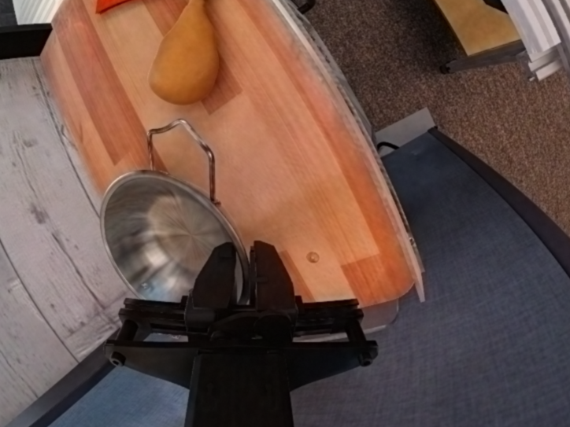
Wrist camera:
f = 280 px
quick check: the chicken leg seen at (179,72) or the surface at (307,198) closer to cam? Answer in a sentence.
In the depth comparison of the chicken leg seen at (179,72) and the surface at (307,198), the closer one is the chicken leg seen at (179,72).
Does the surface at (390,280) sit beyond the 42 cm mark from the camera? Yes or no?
no
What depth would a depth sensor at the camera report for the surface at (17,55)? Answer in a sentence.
The camera sees the surface at (17,55) at a depth of 17.2 cm.
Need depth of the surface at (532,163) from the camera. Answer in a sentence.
Measured from the camera, the surface at (532,163) is 52.9 cm away.
